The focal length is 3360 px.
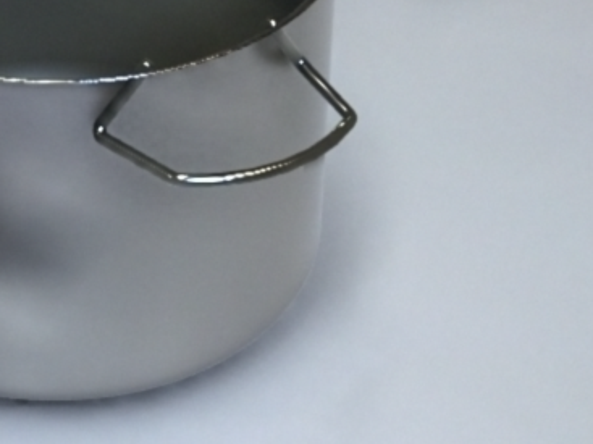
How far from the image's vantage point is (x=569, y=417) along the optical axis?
54.4cm

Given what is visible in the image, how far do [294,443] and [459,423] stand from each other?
1.07 inches

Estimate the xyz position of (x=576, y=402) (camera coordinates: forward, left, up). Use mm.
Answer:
(547, -45, -29)

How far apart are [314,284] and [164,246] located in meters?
0.052

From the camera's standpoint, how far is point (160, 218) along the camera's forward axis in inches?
20.38

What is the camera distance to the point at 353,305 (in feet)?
1.849

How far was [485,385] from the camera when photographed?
54.9 cm

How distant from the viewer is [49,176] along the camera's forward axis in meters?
0.508

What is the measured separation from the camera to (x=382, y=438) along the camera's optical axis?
53.8cm

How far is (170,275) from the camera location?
0.526 metres

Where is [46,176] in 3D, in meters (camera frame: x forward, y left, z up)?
(0.508, 0.038, 0.007)

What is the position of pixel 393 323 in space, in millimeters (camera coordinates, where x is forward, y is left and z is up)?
(560, -16, -17)

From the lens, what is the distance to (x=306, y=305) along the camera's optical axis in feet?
1.847

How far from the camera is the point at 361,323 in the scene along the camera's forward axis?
56.0 centimetres
